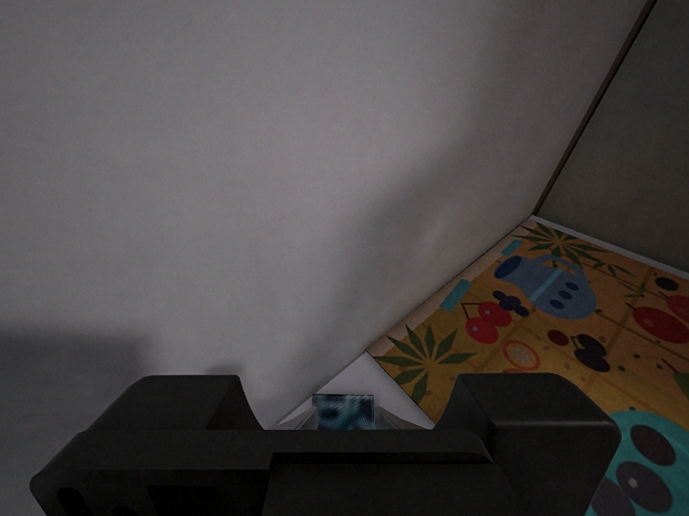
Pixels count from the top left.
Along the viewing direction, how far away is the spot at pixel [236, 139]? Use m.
0.072 metres.
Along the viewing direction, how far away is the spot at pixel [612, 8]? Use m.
0.194 metres.
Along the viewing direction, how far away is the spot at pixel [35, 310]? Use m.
0.062 metres.
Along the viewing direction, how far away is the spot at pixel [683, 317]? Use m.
0.242 metres.
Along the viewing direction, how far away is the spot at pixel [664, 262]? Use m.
0.300 metres.
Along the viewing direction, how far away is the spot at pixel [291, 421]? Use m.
0.102 metres.
